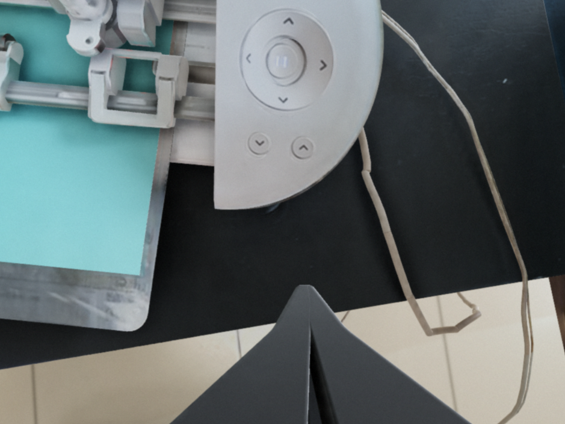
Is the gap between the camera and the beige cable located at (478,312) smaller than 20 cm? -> no
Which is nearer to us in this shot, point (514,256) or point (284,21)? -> Point (284,21) is closer to the camera.
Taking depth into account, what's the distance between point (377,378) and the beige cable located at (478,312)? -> About 28.6 cm, straight-line.
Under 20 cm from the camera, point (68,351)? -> no
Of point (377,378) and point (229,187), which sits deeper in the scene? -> Point (229,187) lies farther out.
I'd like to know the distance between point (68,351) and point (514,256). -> I get 26.1 cm.
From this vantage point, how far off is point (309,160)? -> Depth: 20.7 cm.
